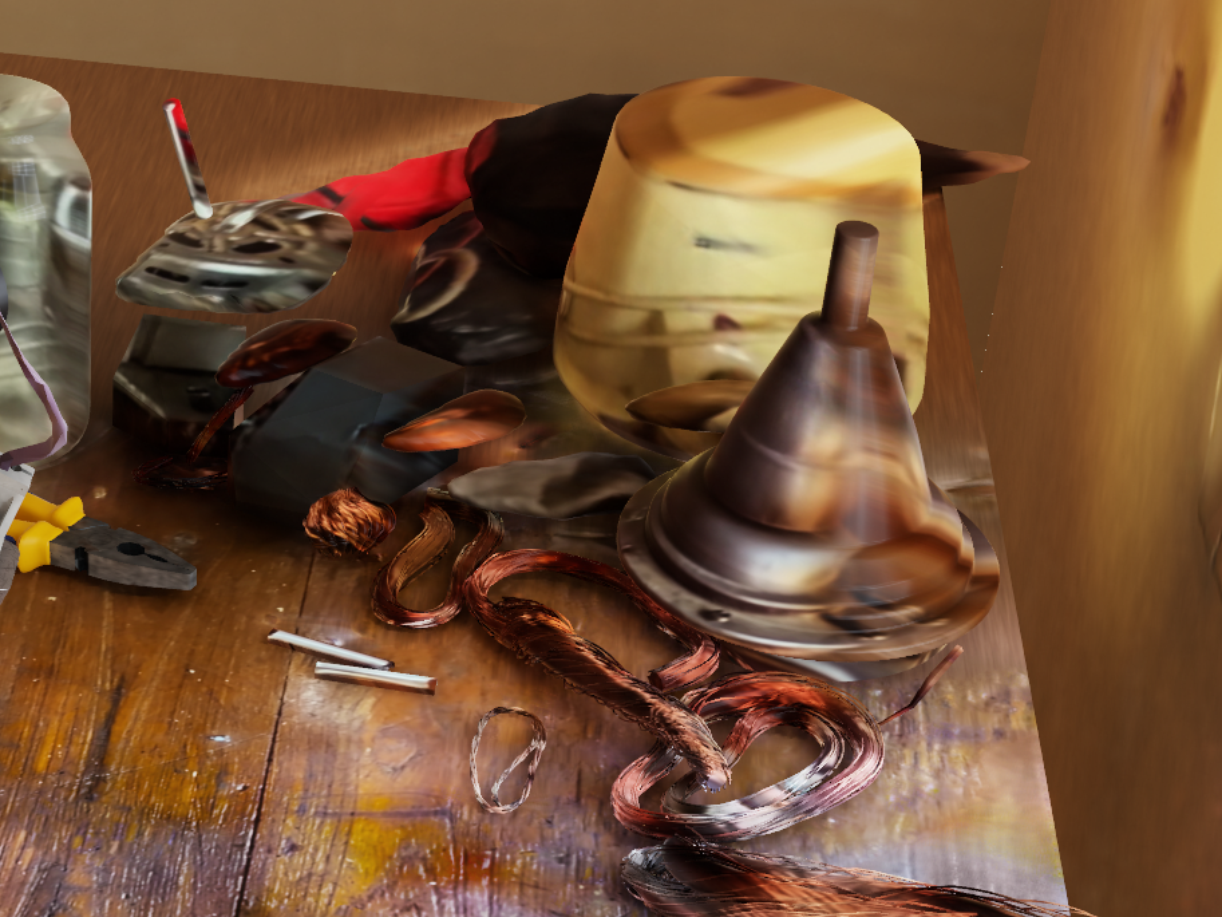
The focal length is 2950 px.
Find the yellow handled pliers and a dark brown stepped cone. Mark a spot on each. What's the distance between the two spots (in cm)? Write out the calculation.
Yellow handled pliers: pixel (159, 568), depth ≈ 150.7 cm
Dark brown stepped cone: pixel (847, 526), depth ≈ 148.8 cm
Gap across the image ≈ 35.0 cm
Depth gap = 150.7 - 148.8 = 1.9 cm
Distance = √(gap across the image² + depth gap²) = √(35.0² + 1.9²) = 35.1 cm
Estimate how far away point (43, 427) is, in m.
1.603
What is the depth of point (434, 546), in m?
1.569
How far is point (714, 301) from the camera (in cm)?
162.8
